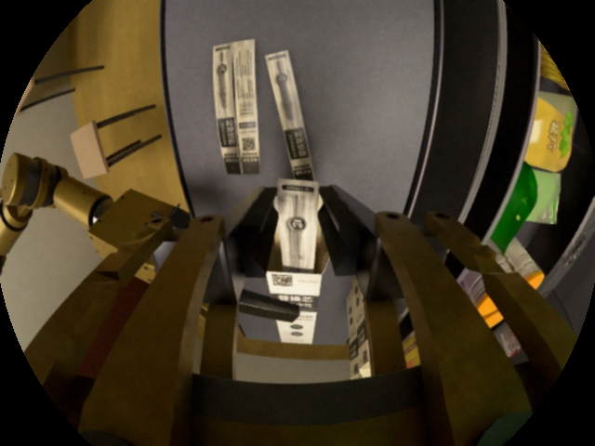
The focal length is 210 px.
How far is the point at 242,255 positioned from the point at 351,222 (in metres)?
0.039

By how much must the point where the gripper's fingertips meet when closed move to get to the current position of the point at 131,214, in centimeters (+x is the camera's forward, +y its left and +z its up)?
(4.5, 17.9, -0.3)

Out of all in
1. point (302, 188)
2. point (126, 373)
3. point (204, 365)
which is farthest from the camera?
point (302, 188)

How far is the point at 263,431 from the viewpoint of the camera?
1.2 centimetres

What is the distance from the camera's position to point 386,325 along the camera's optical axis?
50 mm

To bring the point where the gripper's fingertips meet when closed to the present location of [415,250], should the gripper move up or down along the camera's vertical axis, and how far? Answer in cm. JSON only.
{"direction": "down", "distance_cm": 1.8}

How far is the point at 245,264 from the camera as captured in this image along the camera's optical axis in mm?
70

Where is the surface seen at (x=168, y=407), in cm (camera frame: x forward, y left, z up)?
(1.0, 1.1, -1.5)

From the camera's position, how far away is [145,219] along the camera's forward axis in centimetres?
18.0

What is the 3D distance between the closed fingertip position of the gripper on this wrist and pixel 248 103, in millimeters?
165

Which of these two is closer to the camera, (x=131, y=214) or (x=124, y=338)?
(x=124, y=338)

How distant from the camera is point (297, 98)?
0.210 m

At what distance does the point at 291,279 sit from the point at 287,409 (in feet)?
0.515

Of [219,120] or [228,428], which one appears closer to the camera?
[228,428]

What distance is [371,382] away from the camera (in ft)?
0.056

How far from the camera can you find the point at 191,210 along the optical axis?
0.323 meters

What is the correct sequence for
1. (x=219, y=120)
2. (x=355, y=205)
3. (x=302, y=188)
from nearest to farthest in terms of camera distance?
(x=355, y=205), (x=302, y=188), (x=219, y=120)

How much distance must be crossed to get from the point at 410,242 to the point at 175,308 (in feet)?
0.142

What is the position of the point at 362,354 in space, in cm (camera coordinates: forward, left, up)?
(25.1, -9.3, -19.0)

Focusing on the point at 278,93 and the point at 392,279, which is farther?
the point at 278,93

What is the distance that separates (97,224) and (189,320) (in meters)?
0.230

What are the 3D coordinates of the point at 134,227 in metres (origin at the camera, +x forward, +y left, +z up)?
(0.167, 0.166, -0.004)

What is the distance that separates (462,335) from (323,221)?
99mm

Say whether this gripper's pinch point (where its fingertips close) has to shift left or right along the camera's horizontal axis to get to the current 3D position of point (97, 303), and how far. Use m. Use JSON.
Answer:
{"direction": "left", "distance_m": 0.032}

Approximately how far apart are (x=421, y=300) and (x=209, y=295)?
0.057 meters

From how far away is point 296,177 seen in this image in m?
0.270

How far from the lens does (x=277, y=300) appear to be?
192 mm
